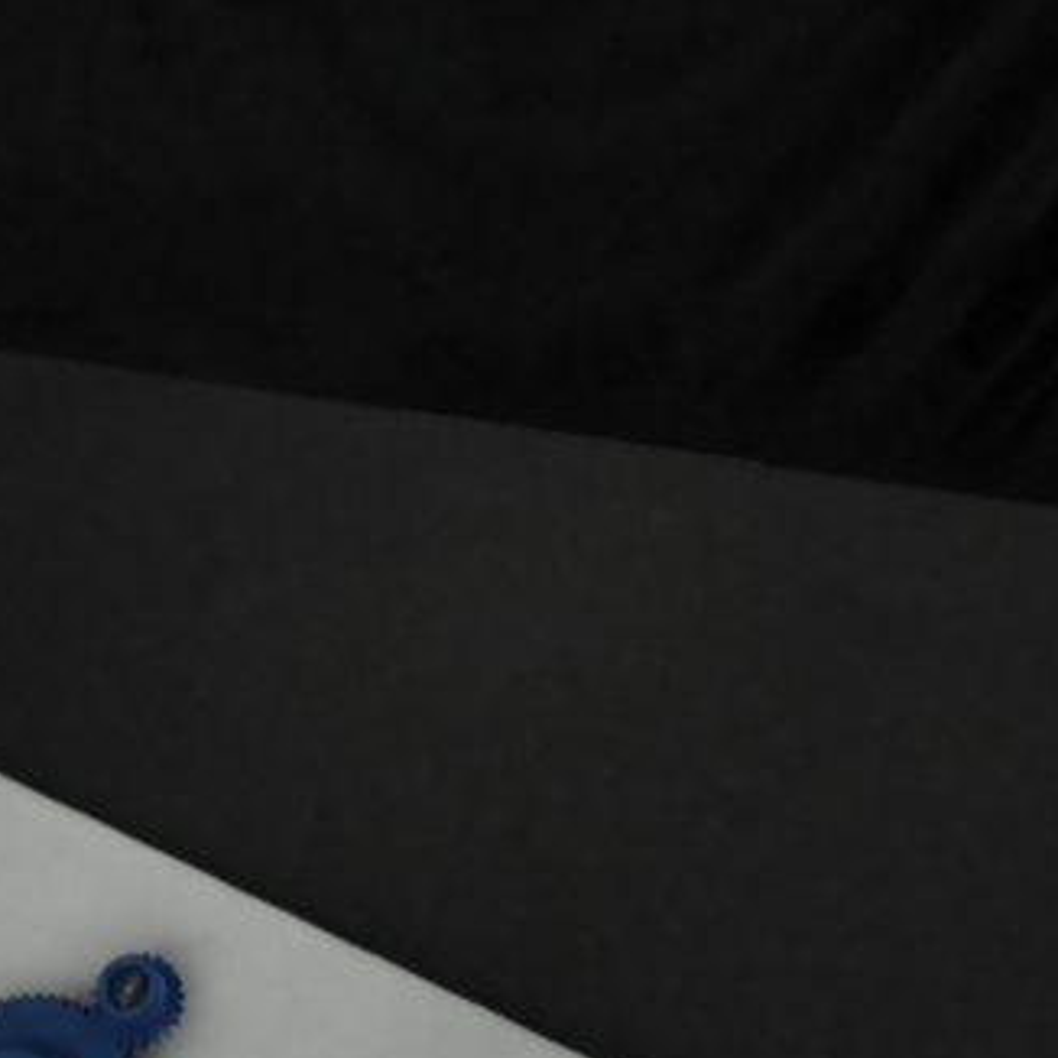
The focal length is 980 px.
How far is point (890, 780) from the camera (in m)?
0.307
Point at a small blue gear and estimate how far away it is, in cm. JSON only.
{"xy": [150, 968], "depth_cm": 24.3}
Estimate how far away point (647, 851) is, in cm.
29.1
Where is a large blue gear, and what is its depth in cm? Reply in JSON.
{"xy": [21, 1049], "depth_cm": 23.2}
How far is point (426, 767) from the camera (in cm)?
30.6
